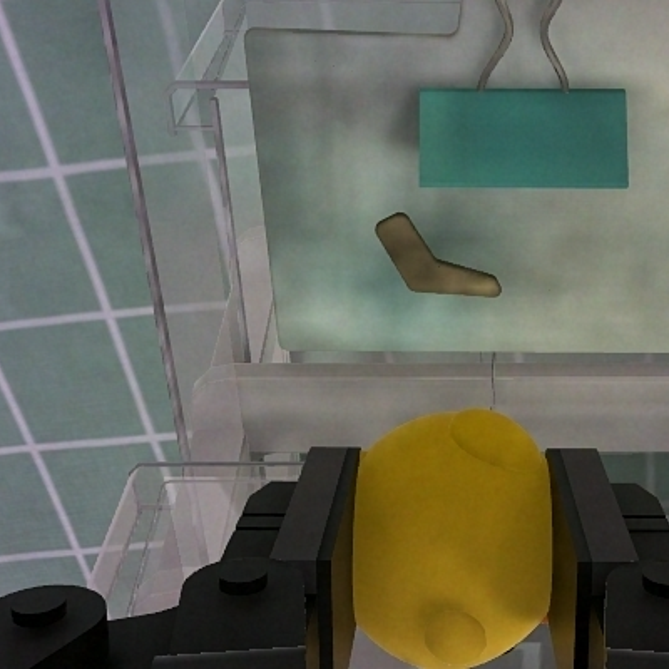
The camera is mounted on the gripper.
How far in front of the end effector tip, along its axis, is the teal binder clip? ~6.8 centimetres.
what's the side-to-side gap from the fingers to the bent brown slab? 0.9 centimetres to the left.
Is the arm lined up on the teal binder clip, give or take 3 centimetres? No.
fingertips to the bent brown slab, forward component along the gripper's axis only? ~8.4 centimetres.
